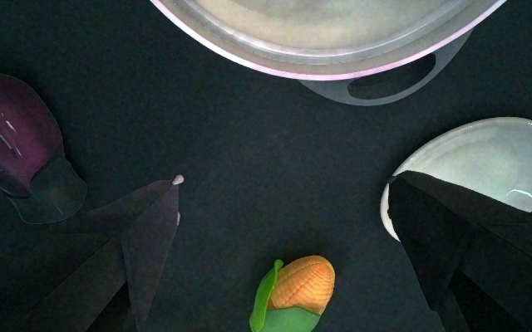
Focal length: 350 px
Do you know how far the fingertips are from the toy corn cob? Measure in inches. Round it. 6
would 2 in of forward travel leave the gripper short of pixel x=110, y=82 Yep
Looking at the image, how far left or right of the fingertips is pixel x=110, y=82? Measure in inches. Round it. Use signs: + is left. +3
